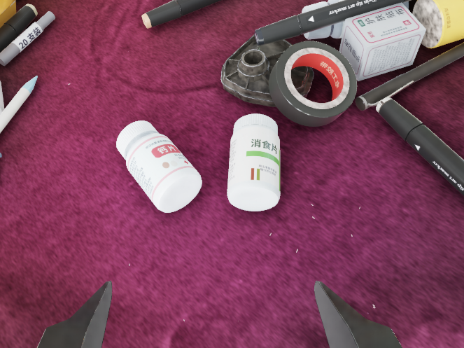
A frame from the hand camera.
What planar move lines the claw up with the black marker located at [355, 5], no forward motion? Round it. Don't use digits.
right four inches, up four inches
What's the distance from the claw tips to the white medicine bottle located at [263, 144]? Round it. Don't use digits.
five inches
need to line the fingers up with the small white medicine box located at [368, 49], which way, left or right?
right
